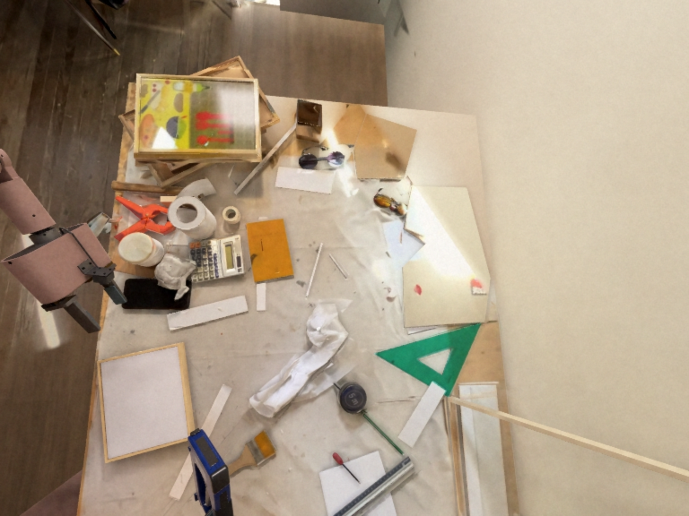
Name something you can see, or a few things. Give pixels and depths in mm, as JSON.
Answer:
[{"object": "green set square", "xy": [412, 353], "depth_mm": 795}, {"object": "blue staple gun", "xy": [213, 477], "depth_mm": 462}, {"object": "white strip", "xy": [209, 310], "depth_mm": 733}, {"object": "cream board", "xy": [457, 288], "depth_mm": 846}, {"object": "paper strip", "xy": [425, 402], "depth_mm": 776}]

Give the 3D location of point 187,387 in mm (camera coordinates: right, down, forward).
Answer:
(-372, 307, 684)

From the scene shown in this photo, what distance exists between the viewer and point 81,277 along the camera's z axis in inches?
19.83

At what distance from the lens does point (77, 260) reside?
50.4 centimetres

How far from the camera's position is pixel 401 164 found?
895mm

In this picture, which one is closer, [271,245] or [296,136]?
[271,245]

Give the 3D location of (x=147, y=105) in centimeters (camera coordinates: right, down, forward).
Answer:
(-48.4, -37.6, 71.0)

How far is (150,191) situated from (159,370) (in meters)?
0.447

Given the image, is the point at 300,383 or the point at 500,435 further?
the point at 500,435

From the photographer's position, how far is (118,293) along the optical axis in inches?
23.22

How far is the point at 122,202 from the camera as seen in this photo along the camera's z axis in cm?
72.5

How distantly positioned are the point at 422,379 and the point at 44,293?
80.7 centimetres

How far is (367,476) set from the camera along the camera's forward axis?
721mm

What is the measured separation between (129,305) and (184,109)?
19.72 inches

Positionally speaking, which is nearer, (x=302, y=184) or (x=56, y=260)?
(x=56, y=260)

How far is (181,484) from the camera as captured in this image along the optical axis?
0.660 metres

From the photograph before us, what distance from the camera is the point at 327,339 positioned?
0.745m

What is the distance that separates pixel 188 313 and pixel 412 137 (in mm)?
823
